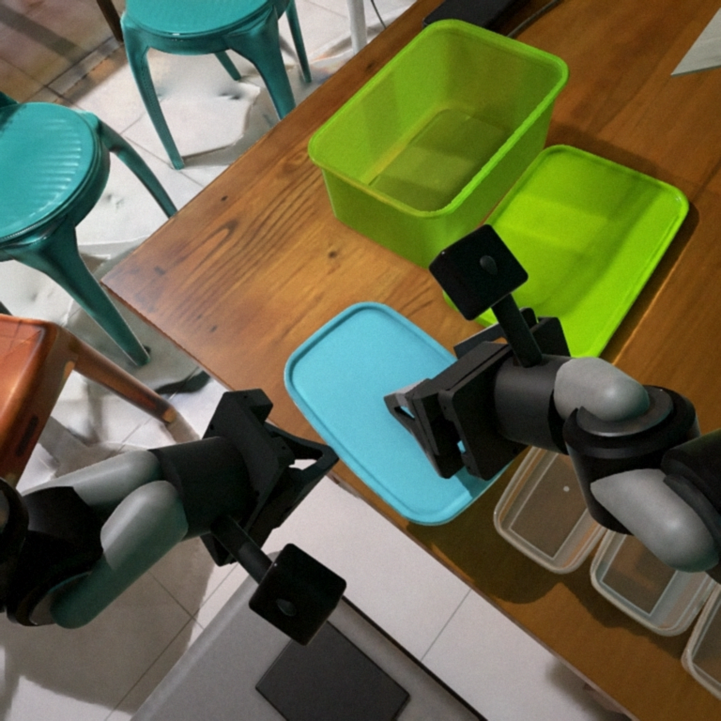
**Question:** need distance the green plastic container at pixel column 395, row 135 to the teal plastic chair at pixel column 263, row 50
Report lengths in centimetres. Answer in JSON.
**Answer:** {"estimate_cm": 89.0}

**Question:** Which is at less depth: the teal plastic chair at pixel column 263, row 50 or the spot at pixel column 27, row 425? Answer in JSON.
**Answer:** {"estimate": "spot at pixel column 27, row 425"}

**Question:** Need depth of the green plastic container at pixel column 395, row 135 from the camera. Report lengths in centimetres. Answer in JSON.
**Answer:** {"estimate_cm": 67.3}

**Question:** Give me the depth of the spot at pixel column 92, row 144. Report lengths in centimetres. Answer in JSON.
**Answer:** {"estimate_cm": 122.6}

**Question:** Camera distance of the spot at pixel column 287, row 214 (centimetres)? Answer in JSON.
**Answer:** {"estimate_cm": 65.9}

**Question:** Estimate how far from the lens the spot at pixel column 651, row 99 is. Report lengths in centimetres. Answer in JSON.
**Answer:** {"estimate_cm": 67.4}

**Question:** Give me the direct distance from the spot at pixel column 401, row 268 to the spot at pixel column 651, row 99. Report lengths in centimetres. Answer in JSON.
**Answer:** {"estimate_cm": 35.3}

